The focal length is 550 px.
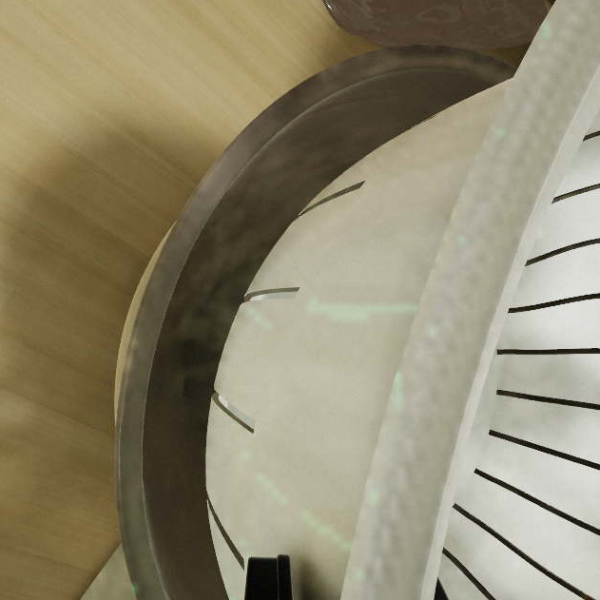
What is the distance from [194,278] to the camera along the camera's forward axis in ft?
0.906

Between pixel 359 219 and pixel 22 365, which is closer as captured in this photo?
pixel 359 219

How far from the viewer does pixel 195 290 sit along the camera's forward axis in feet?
0.921

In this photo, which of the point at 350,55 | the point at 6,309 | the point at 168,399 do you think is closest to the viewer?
the point at 6,309

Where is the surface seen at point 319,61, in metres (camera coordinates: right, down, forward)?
(0.011, -0.137, 0.320)

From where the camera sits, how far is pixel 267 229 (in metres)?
0.296

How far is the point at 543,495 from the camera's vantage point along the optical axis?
0.254 metres

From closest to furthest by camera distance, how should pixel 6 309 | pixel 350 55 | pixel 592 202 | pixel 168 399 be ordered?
pixel 592 202, pixel 6 309, pixel 168 399, pixel 350 55

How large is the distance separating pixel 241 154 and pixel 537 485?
20.7cm

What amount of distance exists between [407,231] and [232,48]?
238mm

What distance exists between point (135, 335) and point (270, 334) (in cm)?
4.0

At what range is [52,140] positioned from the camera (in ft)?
0.810

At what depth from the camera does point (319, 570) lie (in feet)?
0.274

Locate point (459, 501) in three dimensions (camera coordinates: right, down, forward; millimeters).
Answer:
(76, 96, 262)

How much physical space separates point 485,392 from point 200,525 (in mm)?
153

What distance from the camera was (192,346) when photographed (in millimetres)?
286

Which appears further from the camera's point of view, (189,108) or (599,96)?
(189,108)

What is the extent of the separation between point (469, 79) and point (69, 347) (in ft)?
0.673

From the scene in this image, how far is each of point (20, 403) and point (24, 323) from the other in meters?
0.037

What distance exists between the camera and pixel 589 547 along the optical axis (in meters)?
0.238

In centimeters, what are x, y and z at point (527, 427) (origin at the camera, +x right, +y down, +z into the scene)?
(10.8, 6.1, 26.5)

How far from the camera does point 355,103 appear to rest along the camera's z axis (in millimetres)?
205
